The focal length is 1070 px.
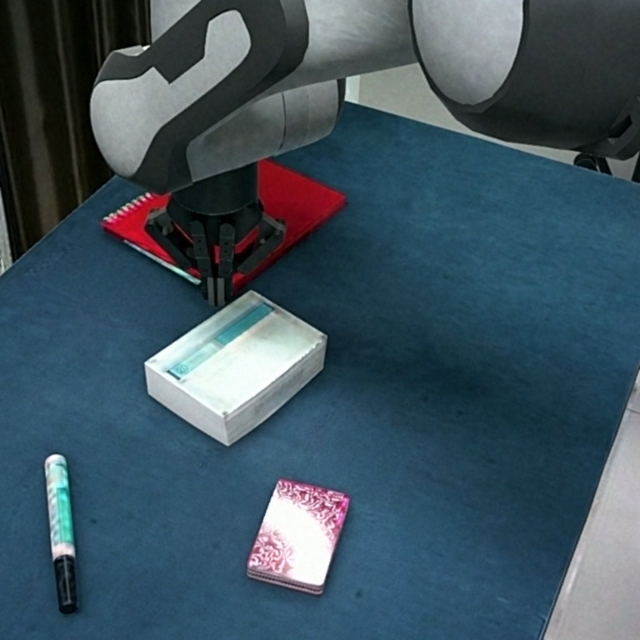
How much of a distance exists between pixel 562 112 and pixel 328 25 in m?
0.218

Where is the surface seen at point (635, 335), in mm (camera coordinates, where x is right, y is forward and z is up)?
(309, 1052, -15)

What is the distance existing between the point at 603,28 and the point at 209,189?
56.4 centimetres

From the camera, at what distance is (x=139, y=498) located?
87.0 centimetres

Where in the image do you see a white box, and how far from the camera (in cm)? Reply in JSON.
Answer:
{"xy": [245, 377], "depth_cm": 92.3}

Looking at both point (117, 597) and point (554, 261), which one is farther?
point (554, 261)

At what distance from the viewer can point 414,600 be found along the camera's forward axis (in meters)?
0.813

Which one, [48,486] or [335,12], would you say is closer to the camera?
[335,12]

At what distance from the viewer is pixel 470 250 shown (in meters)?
1.139

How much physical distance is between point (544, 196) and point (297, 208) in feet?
0.947

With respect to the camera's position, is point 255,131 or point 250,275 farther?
point 250,275

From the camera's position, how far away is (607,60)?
1.135 feet

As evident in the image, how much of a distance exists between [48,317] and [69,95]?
2.472 feet

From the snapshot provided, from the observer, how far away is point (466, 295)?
1083 millimetres

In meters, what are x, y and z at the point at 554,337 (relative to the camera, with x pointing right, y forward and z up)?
(0.228, 1.043, -0.017)

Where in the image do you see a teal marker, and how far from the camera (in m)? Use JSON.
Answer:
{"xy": [62, 497], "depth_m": 0.845}

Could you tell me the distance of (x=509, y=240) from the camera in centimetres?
115.6

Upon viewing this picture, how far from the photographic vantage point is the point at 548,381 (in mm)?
998

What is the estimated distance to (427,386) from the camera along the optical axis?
3.228 feet
